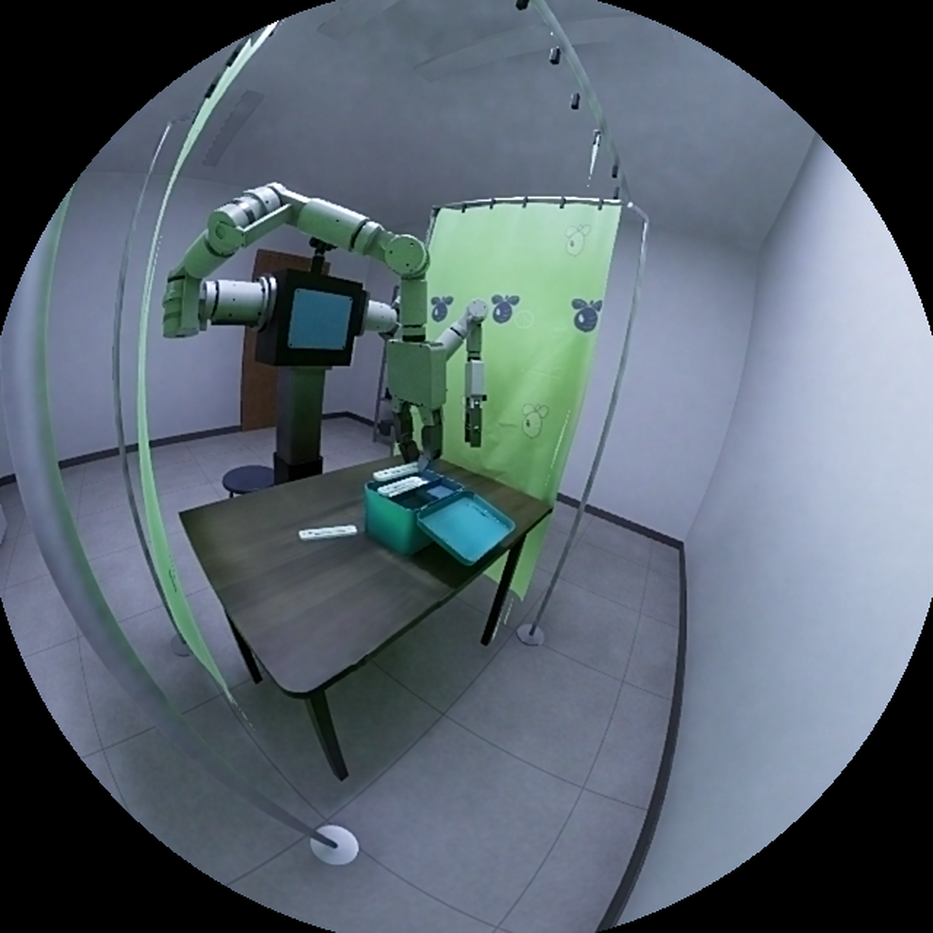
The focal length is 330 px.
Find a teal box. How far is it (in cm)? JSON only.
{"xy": [462, 510], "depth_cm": 79.7}
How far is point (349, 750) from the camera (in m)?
0.779
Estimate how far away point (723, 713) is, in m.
0.645
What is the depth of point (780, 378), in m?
1.157
